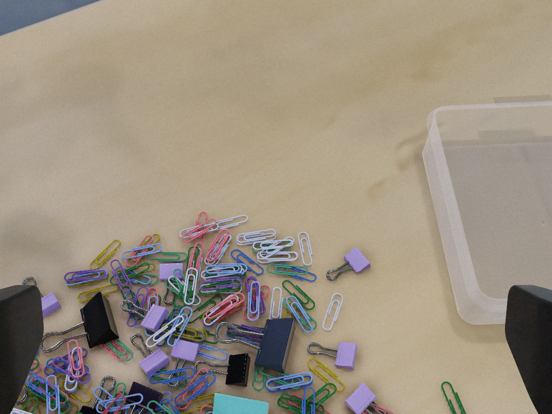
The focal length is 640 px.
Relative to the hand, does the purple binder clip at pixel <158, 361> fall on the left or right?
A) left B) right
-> A) left
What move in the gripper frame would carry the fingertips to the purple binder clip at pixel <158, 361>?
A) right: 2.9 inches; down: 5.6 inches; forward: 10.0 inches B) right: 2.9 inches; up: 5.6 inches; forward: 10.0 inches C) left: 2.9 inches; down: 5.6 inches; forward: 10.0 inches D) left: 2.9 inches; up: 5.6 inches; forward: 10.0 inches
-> C) left: 2.9 inches; down: 5.6 inches; forward: 10.0 inches
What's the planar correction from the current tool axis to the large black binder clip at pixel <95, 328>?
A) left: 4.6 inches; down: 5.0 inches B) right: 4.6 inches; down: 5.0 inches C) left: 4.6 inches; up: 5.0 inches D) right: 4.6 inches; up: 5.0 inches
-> A) left: 4.6 inches; down: 5.0 inches
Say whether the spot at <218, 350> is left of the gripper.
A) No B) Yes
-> B) Yes
